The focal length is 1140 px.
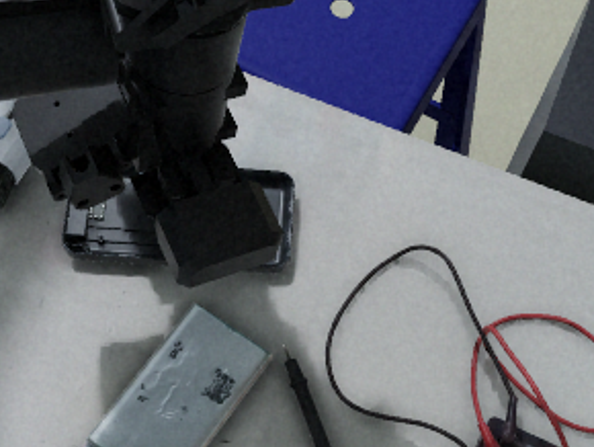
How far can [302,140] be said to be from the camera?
77.5cm

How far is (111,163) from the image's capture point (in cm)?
58.6

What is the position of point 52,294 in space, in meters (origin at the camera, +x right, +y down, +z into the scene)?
(-0.154, 0.045, 0.717)

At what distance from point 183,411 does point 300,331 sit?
3.60 inches

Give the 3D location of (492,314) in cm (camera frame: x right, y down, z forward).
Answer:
(12.6, 5.9, 72.9)

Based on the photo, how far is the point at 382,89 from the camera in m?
1.148

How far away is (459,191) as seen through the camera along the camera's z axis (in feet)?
2.511

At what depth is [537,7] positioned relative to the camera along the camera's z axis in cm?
176.0

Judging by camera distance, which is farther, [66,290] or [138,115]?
[66,290]

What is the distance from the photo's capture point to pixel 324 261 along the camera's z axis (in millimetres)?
738

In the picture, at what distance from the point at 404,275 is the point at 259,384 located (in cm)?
12.0

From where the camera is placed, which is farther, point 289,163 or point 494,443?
point 289,163

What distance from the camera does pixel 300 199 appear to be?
756 mm

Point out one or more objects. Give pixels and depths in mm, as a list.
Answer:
- silver pouch battery (197,386): 685 mm

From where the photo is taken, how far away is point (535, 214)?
0.761 metres

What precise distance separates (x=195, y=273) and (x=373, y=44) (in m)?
0.622

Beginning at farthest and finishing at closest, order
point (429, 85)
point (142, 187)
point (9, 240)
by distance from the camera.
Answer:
point (429, 85), point (9, 240), point (142, 187)

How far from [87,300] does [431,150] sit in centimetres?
25.2
